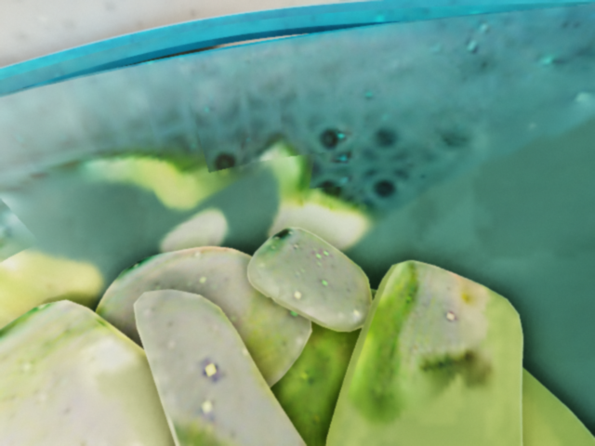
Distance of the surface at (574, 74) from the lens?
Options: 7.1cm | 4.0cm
7.1cm
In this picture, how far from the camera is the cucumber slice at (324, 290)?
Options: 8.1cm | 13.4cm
8.1cm
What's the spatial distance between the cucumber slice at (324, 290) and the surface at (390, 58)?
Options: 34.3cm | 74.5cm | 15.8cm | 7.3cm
7.3cm
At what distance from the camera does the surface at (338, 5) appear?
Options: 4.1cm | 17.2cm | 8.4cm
8.4cm
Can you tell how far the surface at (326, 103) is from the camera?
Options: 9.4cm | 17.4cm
9.4cm
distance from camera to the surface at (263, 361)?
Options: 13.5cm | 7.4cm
7.4cm
